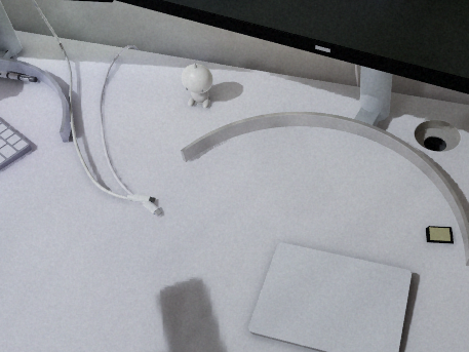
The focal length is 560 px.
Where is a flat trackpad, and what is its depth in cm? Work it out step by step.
Pixel: (349, 302)
Endpoints: (263, 285), (404, 321)
Size in pixels = √((404 - 263)² + (321 - 285)²) = 146 px
Real size ≈ 16.0 cm
Depth = focal length · real size / size in pixels = 560 · 16.0 / 146 = 61.4 cm
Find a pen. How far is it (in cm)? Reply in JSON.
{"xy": [21, 78], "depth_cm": 92.6}
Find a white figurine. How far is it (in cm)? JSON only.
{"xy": [201, 83], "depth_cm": 83.2}
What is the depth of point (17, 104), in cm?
89.2
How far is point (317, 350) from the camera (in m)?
0.58
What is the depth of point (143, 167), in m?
0.78
